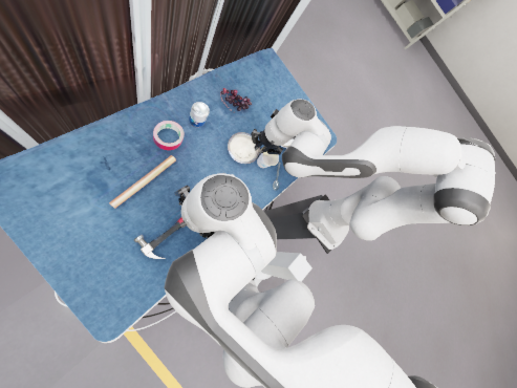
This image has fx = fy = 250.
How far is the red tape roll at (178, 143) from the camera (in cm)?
92.2
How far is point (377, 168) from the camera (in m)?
0.609
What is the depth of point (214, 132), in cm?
104.5
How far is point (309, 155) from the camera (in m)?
0.675
